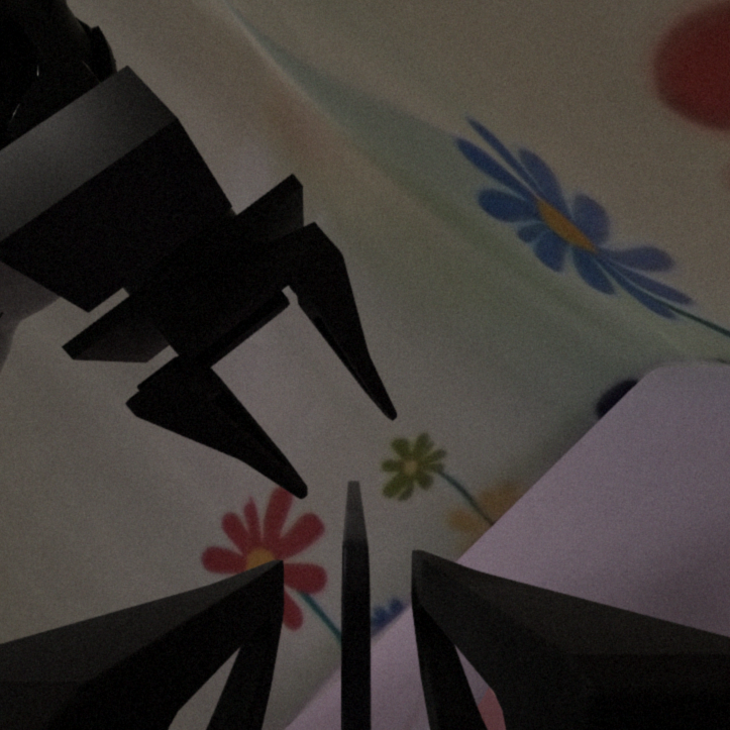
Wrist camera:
### which one closer to camera, point (106, 206) or point (258, 294)?
point (106, 206)

### Is point (112, 619) further away from the camera than point (376, 398)? Answer yes or no.
no

### Camera distance of point (104, 89) in inches? Number only.
3.2

### the depth at point (223, 726) in inches? Number only.
2.9

### Where along the depth axis is point (259, 608), counting from the camera in inches? Number only.
3.2

